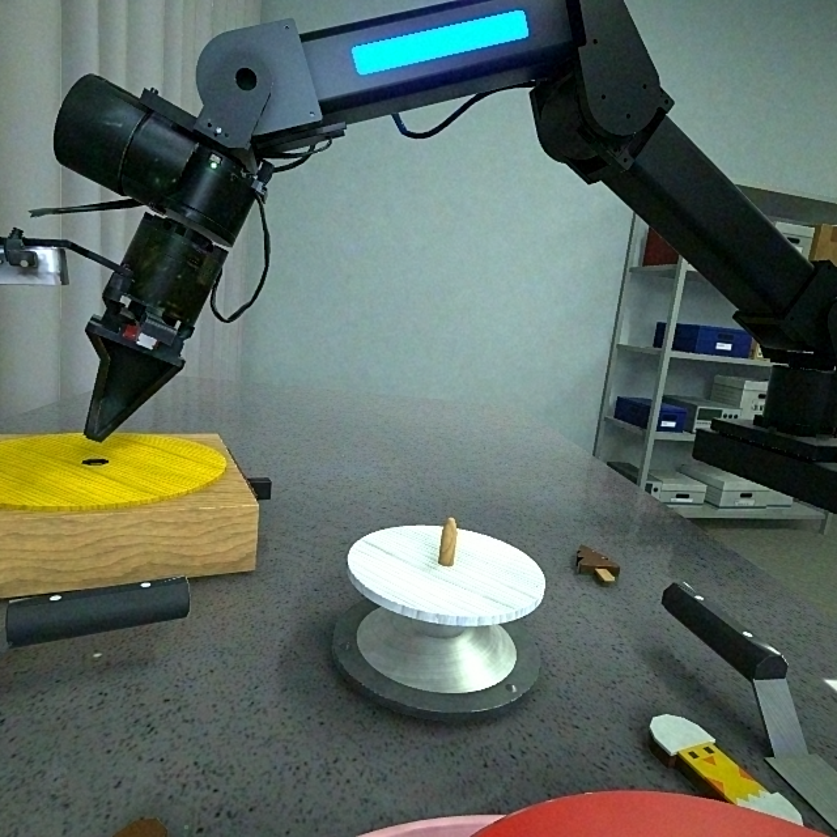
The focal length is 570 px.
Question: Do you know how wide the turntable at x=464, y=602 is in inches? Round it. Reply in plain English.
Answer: About 4 inches across.

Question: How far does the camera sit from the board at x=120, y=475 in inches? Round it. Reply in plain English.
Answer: It's about 15 inches away.

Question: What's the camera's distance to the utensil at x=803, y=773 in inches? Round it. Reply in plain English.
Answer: Roughly 9 inches.

